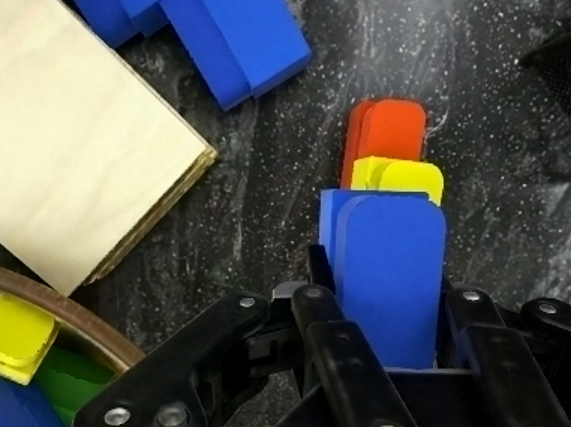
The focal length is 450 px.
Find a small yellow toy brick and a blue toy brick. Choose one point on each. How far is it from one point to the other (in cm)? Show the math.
Small yellow toy brick: at (8, 324), depth ≈ 20.8 cm
Blue toy brick: at (230, 32), depth ≈ 24.1 cm
Difference in the image plane ≈ 18.3 cm
Depth difference = 24.1 − 20.8 = 3.3 cm
Total distance = √(difference in the image plane² + depth difference²) = √(18.3² + 3.3²) = 18.6 cm
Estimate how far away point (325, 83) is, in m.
0.28
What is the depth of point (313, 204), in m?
0.29
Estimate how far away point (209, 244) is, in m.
0.29
